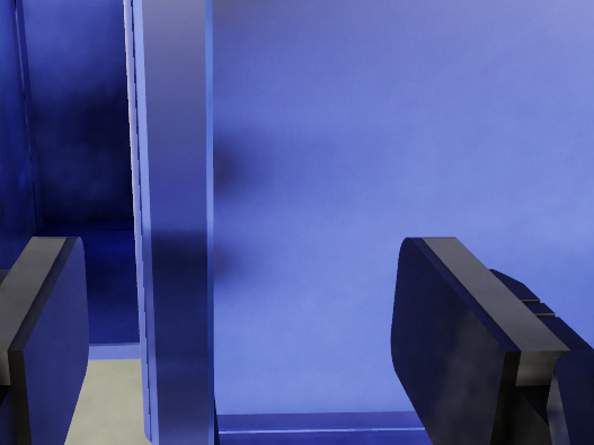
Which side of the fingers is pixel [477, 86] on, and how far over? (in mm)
97 mm to the right.

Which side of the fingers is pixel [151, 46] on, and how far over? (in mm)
13 mm to the left.

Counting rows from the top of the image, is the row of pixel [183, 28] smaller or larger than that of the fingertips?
Smaller.

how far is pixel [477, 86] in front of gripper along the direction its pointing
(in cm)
17.7 cm.

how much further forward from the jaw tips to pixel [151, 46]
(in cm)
0.5 cm.

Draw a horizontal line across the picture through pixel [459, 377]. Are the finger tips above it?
Yes.

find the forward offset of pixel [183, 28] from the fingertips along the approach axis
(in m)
0.005 m.

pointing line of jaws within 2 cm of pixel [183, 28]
No.

